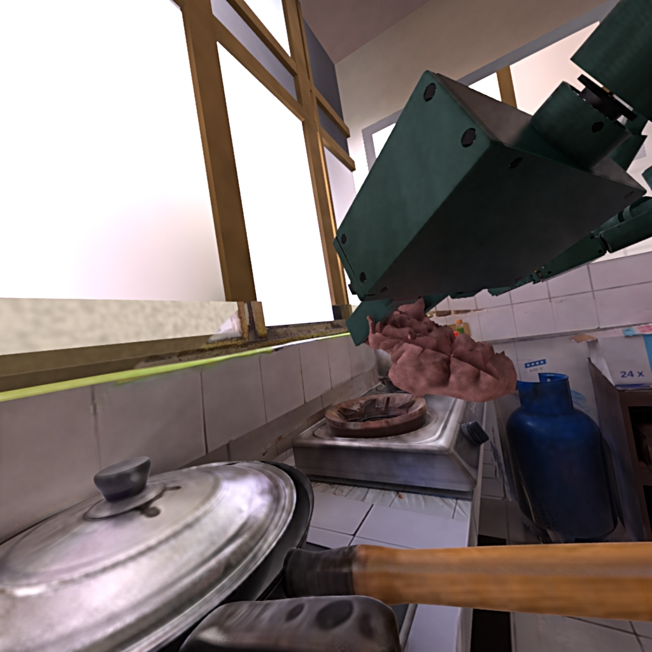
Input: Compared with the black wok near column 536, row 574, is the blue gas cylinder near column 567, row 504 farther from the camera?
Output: yep
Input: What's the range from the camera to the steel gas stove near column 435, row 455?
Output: 50 cm
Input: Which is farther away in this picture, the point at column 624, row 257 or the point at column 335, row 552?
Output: the point at column 624, row 257
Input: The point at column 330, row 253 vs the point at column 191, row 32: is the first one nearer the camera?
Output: nope
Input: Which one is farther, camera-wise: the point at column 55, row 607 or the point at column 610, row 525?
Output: the point at column 610, row 525
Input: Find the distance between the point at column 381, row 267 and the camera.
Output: 14 cm
